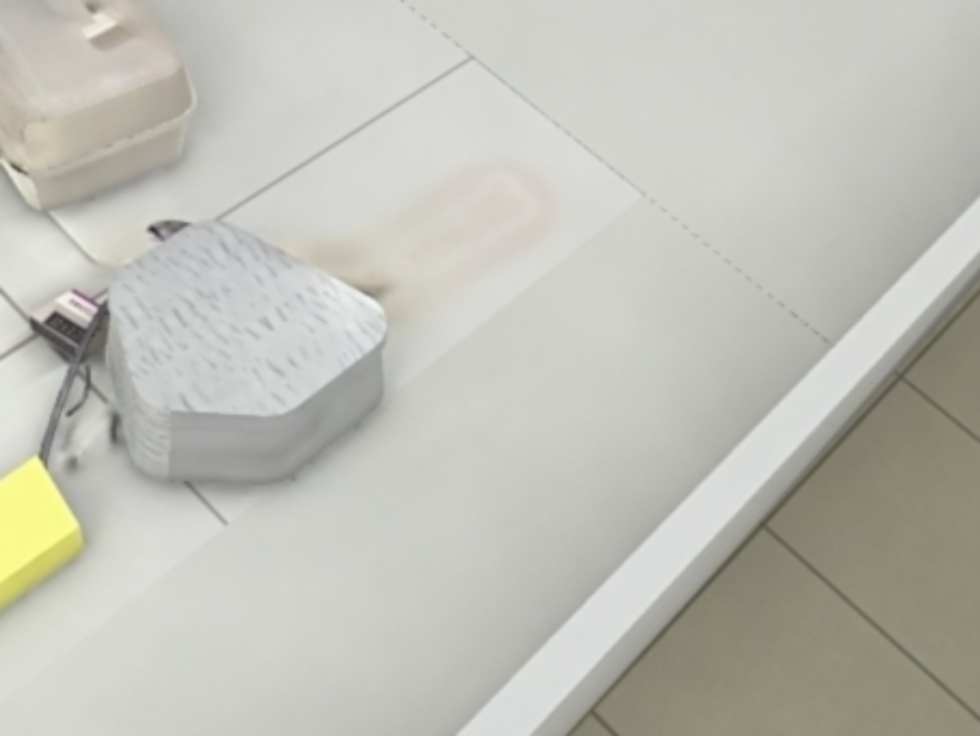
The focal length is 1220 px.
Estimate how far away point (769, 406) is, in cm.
101.8
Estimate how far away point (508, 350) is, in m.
1.006
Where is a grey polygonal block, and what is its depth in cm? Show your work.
Position in the image: (279, 359)
Endpoints: (106, 346), (381, 360)
Apparent size = √((381 - 106)² + (360 - 346)²) = 275 px
True size ≈ 19.9 cm
Depth = focal length × true size / apparent size = 1220 × 19.9 / 275 = 88.3 cm
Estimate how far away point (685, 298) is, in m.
1.069
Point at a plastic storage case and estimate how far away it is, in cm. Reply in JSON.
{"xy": [9, 63], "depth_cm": 93.1}
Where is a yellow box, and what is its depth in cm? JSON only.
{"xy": [11, 553], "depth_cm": 79.9}
